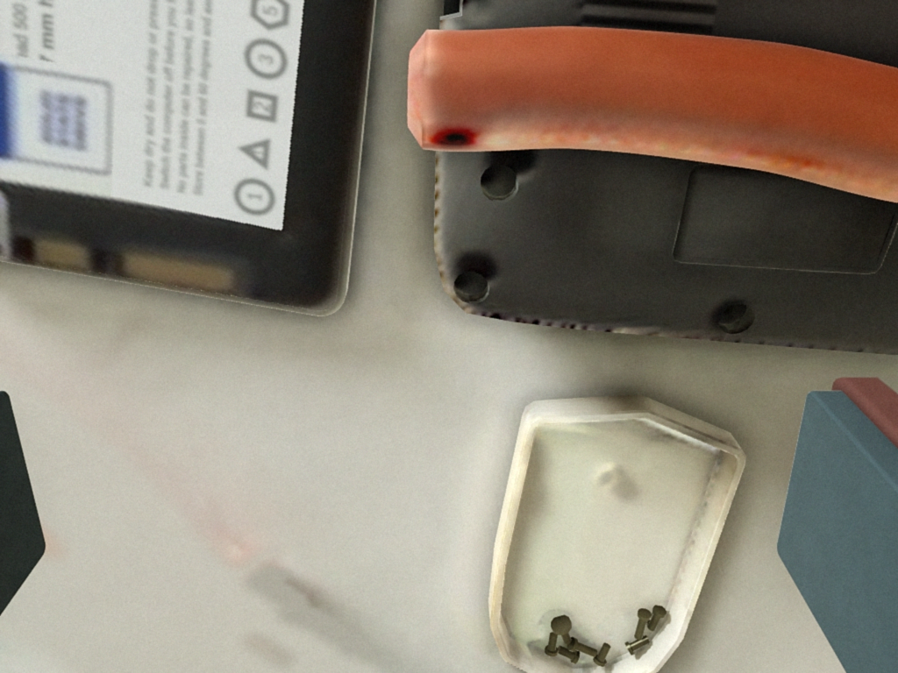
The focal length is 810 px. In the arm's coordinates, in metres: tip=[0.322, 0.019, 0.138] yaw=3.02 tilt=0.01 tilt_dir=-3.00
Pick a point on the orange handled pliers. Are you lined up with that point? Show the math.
Orange handled pliers: at (637, 100)
Going straight down, the gripper lands at: (423, 258)
Gap right in the picture ~ 0.025 m
Gap up in the picture ~ 0.033 m
Picture right, in the arm's axes = (cos(yaw), sin(yaw)) = (cos(3.02), sin(3.02)) = (-0.993, 0.121)
Picture up, in the arm's axes = (-sin(yaw), cos(yaw)) = (-0.121, -0.993)
Move = gap right * picture right + gap up * picture up = 0.025 * (-0.993, 0.121) + 0.033 * (-0.121, -0.993) = (-0.029, -0.030) m
New position = tip + move = (0.322, 0.019) + (-0.029, -0.030) = (0.293, -0.011) m
Distance to move = sqrt((-0.029)**2 + (-0.030)**2) = 0.042 m
Lined up (within 0.02 m)? 0.042 >= 0.02, so no
